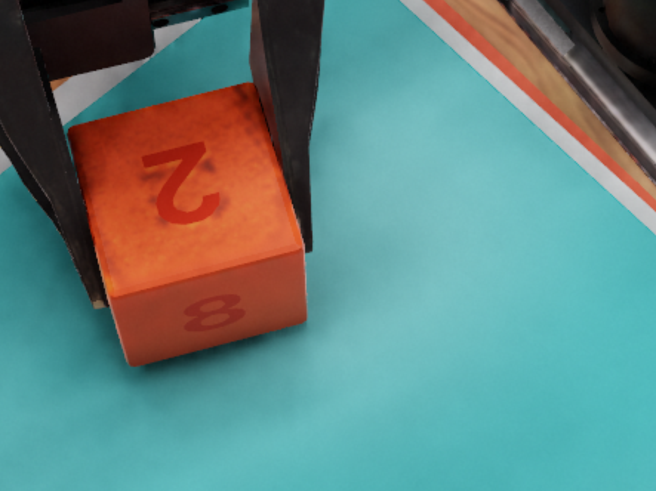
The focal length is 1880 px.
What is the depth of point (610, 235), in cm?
63.0
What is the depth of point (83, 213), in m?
0.577
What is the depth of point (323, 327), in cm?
62.3
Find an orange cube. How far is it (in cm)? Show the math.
Position in the image: (209, 170)
Edges: (163, 103), (223, 343)
Span in pixels = sqrt((223 - 163)^2 + (343 - 103)^2) = 247 px
Real span ≈ 8.2 cm
Depth = focal length * real span / span in pixels = 1880 * 8.2 / 247 = 62.4 cm
